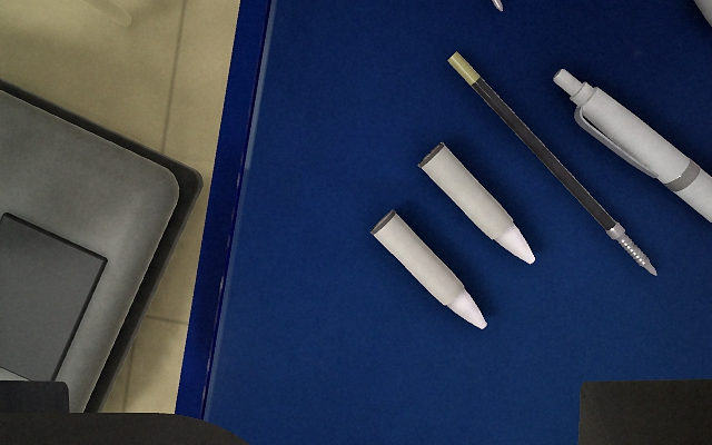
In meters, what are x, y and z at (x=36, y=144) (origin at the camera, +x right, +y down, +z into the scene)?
(-0.423, -0.104, 0.743)

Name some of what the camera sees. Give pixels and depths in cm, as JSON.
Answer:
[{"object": "black refill", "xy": [604, 219], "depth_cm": 20.1}]

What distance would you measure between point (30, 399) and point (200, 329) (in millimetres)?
123

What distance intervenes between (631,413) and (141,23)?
0.988 meters

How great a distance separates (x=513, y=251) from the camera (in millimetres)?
199

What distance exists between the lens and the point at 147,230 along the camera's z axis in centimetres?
76.7

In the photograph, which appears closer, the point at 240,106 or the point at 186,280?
the point at 240,106

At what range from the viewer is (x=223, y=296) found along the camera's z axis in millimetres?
212

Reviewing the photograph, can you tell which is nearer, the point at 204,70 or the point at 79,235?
the point at 79,235

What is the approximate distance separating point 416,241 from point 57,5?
95.0cm

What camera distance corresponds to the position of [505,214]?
0.197m

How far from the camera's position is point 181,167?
0.845 metres

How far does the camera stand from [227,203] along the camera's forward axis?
20.5 centimetres

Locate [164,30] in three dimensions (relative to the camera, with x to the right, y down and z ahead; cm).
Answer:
(-31.4, -31.4, 91.9)

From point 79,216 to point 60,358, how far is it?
19.6 centimetres

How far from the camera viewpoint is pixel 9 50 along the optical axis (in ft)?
3.018

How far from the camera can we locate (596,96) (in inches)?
7.54

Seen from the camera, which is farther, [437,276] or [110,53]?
[110,53]
